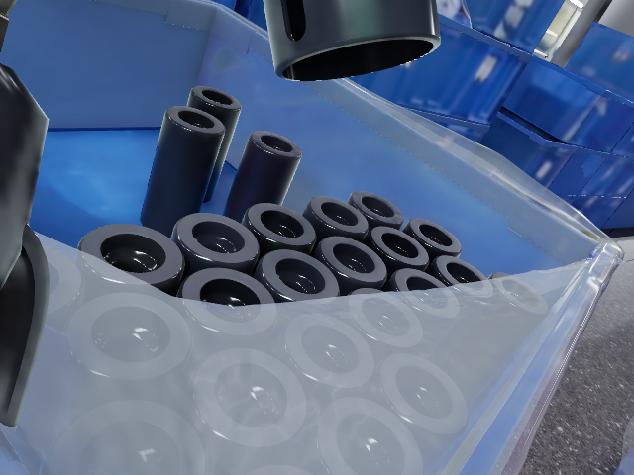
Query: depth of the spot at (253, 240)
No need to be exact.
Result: approximately 29 centimetres
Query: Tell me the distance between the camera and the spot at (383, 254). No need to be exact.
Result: approximately 35 centimetres
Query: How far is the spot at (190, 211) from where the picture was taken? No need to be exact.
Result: approximately 43 centimetres
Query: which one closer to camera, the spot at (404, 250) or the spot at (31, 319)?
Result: the spot at (31, 319)
